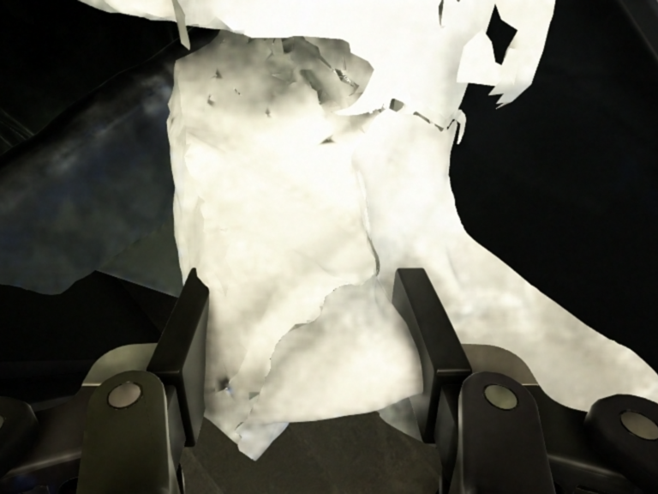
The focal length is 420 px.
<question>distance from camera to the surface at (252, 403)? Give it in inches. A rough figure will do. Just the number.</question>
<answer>3</answer>
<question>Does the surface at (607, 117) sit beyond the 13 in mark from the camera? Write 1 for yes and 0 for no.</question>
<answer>0</answer>
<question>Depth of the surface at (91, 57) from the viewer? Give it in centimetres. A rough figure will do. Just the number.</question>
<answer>57</answer>
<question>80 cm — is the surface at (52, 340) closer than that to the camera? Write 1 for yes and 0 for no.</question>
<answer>1</answer>
